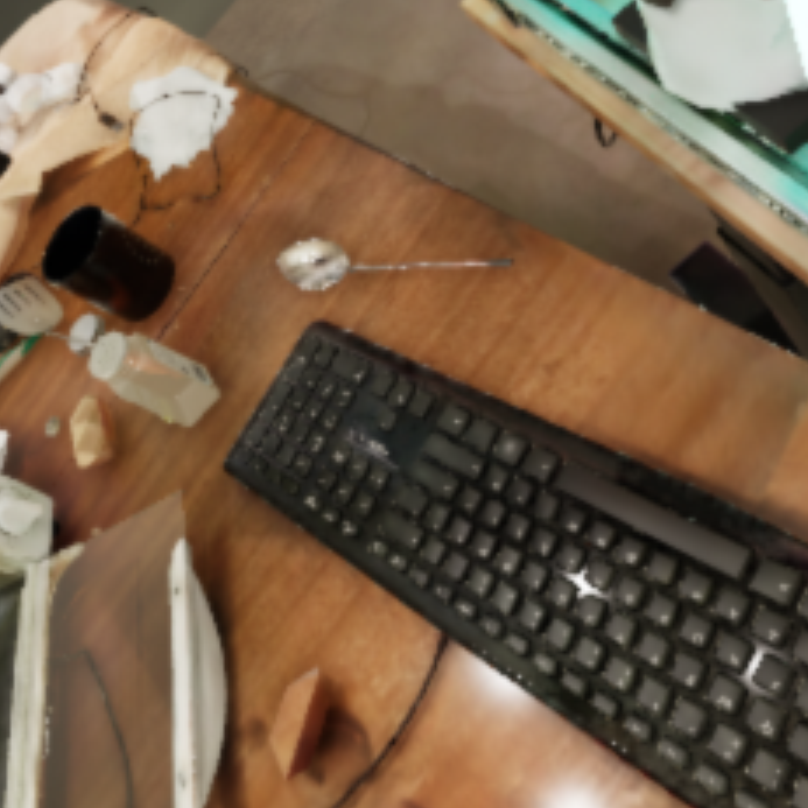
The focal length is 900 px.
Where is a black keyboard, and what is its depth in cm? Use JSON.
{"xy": [554, 547], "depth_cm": 51.5}
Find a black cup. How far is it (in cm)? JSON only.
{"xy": [99, 250], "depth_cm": 80.9}
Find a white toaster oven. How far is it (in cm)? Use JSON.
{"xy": [12, 711], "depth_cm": 69.5}
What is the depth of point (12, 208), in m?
1.08
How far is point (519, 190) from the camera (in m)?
1.68
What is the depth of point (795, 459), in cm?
47.8
